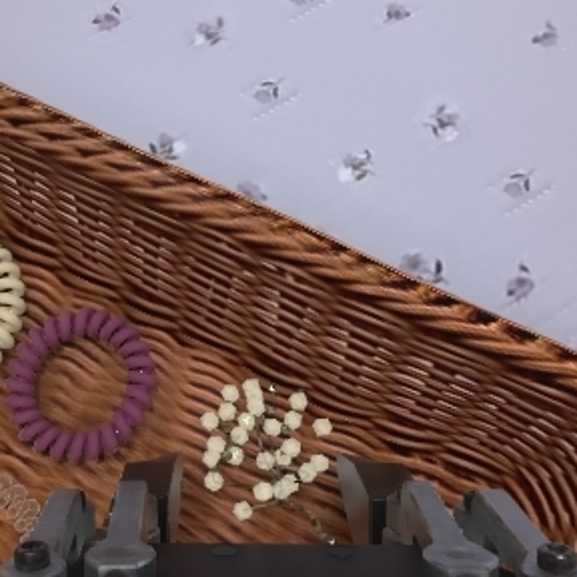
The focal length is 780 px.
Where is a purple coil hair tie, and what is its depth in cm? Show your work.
Position in the image: (59, 443)
Opposite edges: (11, 408), (153, 361)
Span in pixels = sqrt((153 - 11)^2 + (408 - 361)^2) = 150 px
Actual span: about 4.8 cm
Depth = focal length * actual span / span in pixels = 780 * 4.8 / 150 = 25.0 cm
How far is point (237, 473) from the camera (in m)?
0.252
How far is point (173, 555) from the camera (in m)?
0.135
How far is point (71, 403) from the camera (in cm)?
26.1
